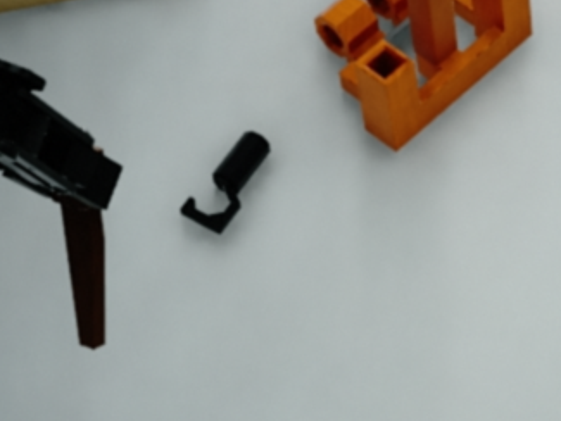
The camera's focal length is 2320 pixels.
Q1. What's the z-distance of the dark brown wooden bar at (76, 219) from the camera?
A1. Roughly 73.6 cm.

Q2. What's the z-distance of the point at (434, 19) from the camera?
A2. Roughly 90.1 cm.

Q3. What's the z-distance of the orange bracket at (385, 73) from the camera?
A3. Roughly 91.0 cm.

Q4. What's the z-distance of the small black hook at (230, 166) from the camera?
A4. Roughly 90.9 cm.

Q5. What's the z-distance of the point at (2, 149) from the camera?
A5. Roughly 65.3 cm.

